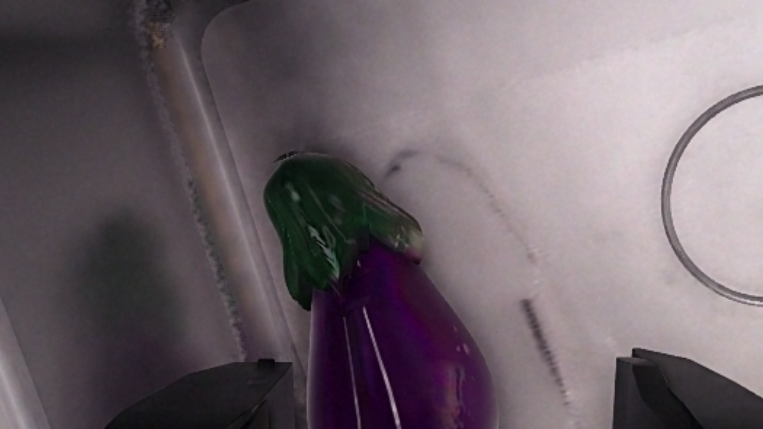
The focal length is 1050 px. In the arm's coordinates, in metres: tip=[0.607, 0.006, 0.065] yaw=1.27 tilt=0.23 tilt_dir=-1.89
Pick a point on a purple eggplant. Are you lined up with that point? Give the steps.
Purple eggplant: at (400, 354)
Where the gripper would land: (498, 335)
Gap right in the picture ≈ -0.016 m
Gap up in the picture ≈ 0.000 m
Picture right, in the arm's axes = (cos(yaw), sin(yaw)) = (cos(1.27), sin(1.27)) = (0.296, 0.955)
Picture up, in the arm's axes = (-sin(yaw), cos(yaw)) = (-0.955, 0.296)
Move = gap right · picture right + gap up · picture up = -0.016 · (0.296, 0.955) + 0.000 · (-0.955, 0.296) = (-0.005, -0.015) m
New position = tip + move = (0.607, 0.006) + (-0.005, -0.015) = (0.602, -0.009) m
Length of the move = √((-0.005)² + (-0.015)²) = 0.016 m
Lined up (within 0.02 m)? 0.016 < 0.02, so yes
